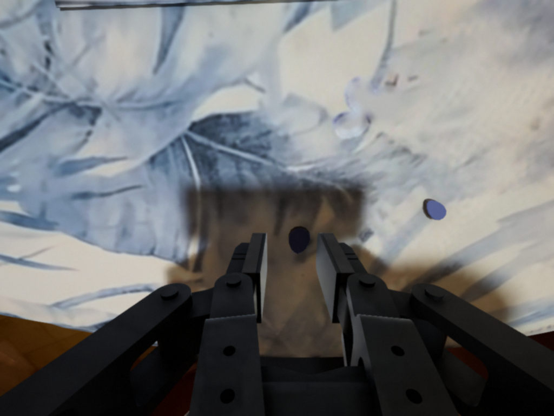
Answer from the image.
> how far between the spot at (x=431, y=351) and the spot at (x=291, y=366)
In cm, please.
32.1 cm.
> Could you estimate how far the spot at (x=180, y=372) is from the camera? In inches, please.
3.0 in.
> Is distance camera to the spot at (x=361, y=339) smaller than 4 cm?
No.
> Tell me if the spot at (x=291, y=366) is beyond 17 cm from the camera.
Yes.
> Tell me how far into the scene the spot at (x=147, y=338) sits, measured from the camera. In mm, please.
62 mm.
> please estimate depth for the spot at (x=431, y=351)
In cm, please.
7.5 cm.
